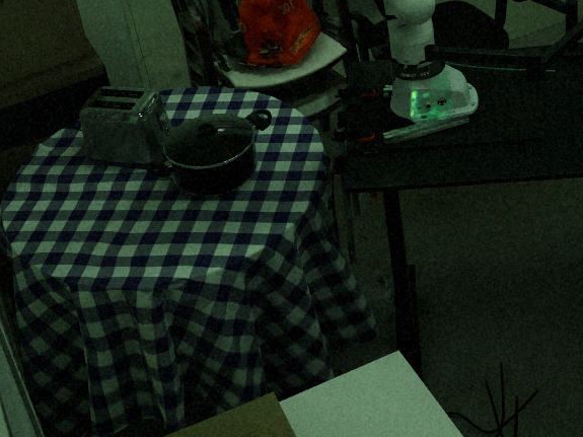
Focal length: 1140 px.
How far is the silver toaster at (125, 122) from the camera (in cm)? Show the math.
Physical span ≈ 22.5 cm
Edges: (123, 167), (127, 87)
Apparent span = √((127 - 123)² + (167 - 87)²) = 80 px
Depth = focal length × physical span / apparent span = 1140 × 22.5 / 80 = 320.6 cm
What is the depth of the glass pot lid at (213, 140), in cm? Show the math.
Physical span ≈ 24.8 cm
Edges: (163, 150), (254, 132)
Apparent span = √((254 - 163)² + (150 - 132)²) = 93 px
Depth = focal length × physical span / apparent span = 1140 × 24.8 / 93 = 304.0 cm
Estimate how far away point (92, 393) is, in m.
2.95
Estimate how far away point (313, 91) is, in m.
4.04
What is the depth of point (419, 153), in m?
2.86
